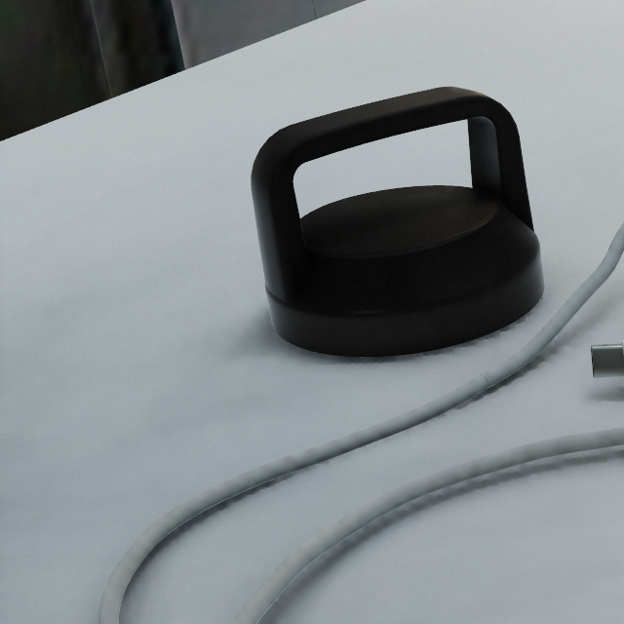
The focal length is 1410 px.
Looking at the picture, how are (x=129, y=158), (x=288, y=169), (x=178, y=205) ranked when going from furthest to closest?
1. (x=129, y=158)
2. (x=178, y=205)
3. (x=288, y=169)

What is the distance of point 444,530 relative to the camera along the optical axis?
0.918ft

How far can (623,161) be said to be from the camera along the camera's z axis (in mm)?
484

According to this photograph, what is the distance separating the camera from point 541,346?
1.126 feet

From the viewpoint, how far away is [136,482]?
0.321 meters

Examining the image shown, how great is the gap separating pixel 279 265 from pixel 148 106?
1.113ft

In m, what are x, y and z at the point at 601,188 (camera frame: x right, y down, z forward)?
(0.095, -0.040, 0.461)

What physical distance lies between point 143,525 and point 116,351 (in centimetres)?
10.3

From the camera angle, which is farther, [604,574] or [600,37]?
[600,37]

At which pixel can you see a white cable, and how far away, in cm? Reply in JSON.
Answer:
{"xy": [151, 534], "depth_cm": 28.8}

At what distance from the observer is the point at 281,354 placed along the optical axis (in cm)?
37.6

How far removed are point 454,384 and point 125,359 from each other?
0.100 metres

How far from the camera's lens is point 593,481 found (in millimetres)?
288

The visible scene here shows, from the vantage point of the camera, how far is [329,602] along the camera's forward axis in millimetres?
263

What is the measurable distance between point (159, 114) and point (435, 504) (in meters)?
0.416

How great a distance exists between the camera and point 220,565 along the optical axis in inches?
11.09

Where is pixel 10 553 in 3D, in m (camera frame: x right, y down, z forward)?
(-0.064, 0.051, 0.300)

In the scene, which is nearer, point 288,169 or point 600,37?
point 288,169
